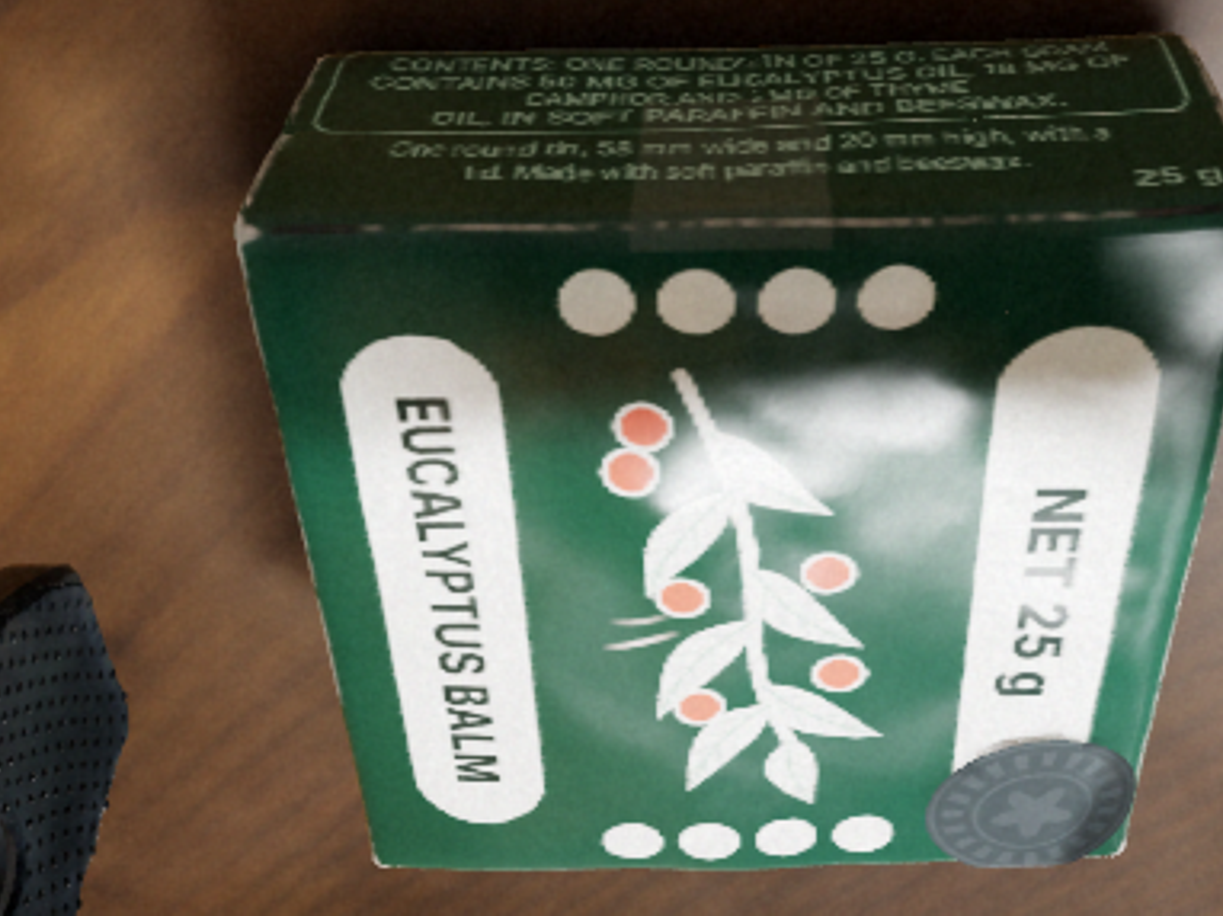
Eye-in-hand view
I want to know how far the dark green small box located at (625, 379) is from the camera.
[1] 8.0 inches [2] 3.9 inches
2
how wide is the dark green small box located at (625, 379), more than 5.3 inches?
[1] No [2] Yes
1
